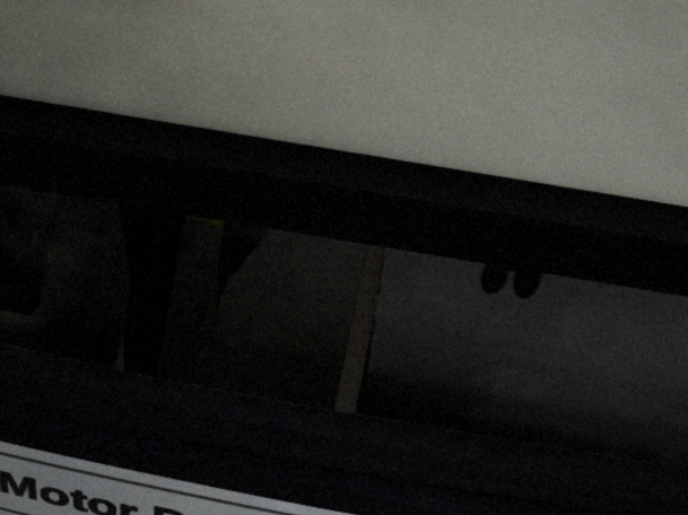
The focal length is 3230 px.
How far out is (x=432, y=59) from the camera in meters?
0.48

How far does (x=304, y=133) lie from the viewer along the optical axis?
1.647 ft

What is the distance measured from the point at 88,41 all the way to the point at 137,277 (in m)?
0.34

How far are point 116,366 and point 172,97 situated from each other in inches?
8.62

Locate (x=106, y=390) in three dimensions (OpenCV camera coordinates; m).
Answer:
(-0.038, 0.021, 0.518)

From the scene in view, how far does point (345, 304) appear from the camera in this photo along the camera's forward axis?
0.77 metres

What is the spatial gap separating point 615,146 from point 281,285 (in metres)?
0.29

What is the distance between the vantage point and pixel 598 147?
49.2cm

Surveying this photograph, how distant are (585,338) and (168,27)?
265 mm

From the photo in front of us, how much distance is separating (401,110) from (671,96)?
4.2cm

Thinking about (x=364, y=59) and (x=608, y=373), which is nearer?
(x=364, y=59)

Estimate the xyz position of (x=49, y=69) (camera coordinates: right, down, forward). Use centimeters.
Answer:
(-4.6, -2.9, 49.9)

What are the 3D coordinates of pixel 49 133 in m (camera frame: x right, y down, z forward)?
(-0.046, -0.019, 0.505)

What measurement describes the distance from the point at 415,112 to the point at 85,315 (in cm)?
23.8

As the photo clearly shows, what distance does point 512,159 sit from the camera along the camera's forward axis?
0.50m

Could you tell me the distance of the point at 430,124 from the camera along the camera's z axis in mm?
494

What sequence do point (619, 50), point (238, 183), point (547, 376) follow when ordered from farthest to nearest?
1. point (547, 376)
2. point (238, 183)
3. point (619, 50)

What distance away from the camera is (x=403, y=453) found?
516 millimetres

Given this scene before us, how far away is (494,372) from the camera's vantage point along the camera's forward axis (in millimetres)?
725

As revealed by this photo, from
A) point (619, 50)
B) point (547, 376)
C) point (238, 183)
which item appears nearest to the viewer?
point (619, 50)

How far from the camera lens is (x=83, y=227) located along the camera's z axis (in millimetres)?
734

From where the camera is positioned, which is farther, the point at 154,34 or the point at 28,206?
the point at 28,206
